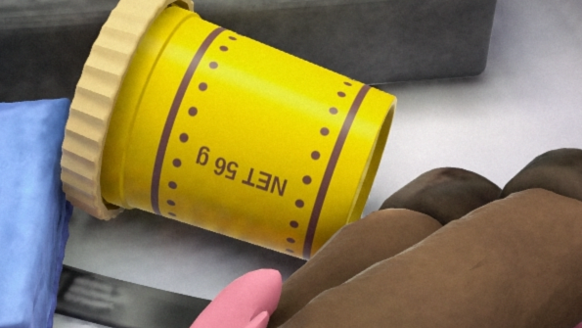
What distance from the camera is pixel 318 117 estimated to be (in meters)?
0.233

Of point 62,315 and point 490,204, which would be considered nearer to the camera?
point 490,204

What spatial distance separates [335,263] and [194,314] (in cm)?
4.4

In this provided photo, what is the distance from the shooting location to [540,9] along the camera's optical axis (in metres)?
0.319

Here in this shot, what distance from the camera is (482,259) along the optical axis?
18.2 centimetres

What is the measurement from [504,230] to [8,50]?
0.132m

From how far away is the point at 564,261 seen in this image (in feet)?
0.626

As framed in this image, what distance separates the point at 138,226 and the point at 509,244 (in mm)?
101

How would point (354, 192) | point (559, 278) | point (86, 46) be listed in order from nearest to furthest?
point (559, 278)
point (354, 192)
point (86, 46)

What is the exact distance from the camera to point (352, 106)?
23.5 centimetres

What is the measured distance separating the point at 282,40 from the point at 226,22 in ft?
0.047

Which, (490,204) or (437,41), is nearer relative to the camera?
(490,204)

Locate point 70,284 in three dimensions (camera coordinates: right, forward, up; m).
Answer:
(-0.045, 0.248, -0.025)

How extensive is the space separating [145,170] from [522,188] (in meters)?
0.075

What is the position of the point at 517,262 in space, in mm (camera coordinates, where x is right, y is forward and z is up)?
(35, 186, -15)

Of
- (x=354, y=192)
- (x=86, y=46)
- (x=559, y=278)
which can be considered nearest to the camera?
(x=559, y=278)

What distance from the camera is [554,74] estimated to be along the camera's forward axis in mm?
301

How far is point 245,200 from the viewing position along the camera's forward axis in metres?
0.235

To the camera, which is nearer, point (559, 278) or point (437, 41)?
point (559, 278)

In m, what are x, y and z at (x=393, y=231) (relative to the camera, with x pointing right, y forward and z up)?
(0.018, 0.216, -0.012)

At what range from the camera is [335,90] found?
23.8 centimetres

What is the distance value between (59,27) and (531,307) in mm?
133

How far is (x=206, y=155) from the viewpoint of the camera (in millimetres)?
233
